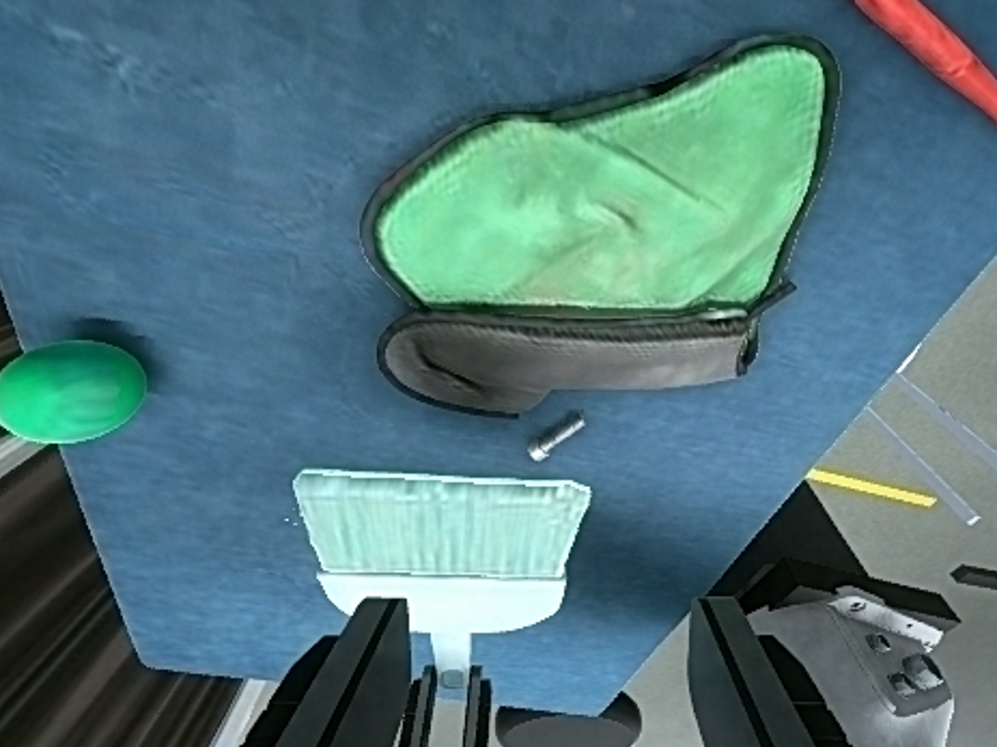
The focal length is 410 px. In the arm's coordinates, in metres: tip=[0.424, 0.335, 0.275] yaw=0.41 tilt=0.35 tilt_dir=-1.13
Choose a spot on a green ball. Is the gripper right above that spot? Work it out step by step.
Green ball: at (93, 375)
Spot straight below the gripper: (551, 261)
Error right in the image ≈ -0.273 m
Error up in the image ≈ -0.062 m
Image right, in the arm's axes = (cos(yaw), sin(yaw)) = (cos(0.41), sin(0.41)) = (0.917, 0.399)
Image up, in the arm's axes = (-sin(yaw), cos(yaw)) = (-0.399, 0.917)
Move = error right · image right + error up · image up = -0.273 · (0.917, 0.399) + (-0.062) · (-0.399, 0.917) = (-0.226, -0.166) m
Target = tip + move = (0.424, 0.335) + (-0.226, -0.166) = (0.198, 0.169) m
Distance to move = √((-0.226)² + (-0.166)²) = 0.280 m
Lined up (within 0.02 m)? 0.280 ≥ 0.02, so no
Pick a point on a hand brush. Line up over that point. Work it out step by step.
Hand brush: at (367, 519)
Spot straight below the gripper: (551, 261)
Error right in the image ≈ -0.079 m
Error up in the image ≈ -0.074 m
Image right, in the arm's axes = (cos(yaw), sin(yaw)) = (cos(0.41), sin(0.41)) = (0.917, 0.399)
Image up, in the arm's axes = (-sin(yaw), cos(yaw)) = (-0.399, 0.917)
Move = error right · image right + error up · image up = -0.079 · (0.917, 0.399) + (-0.074) · (-0.399, 0.917) = (-0.043, -0.099) m
Target = tip + move = (0.424, 0.335) + (-0.043, -0.099) = (0.381, 0.236) m
Distance to move = √((-0.043)² + (-0.099)²) = 0.108 m
Already lined up (within 0.02 m)? 0.108 ≥ 0.02, so no
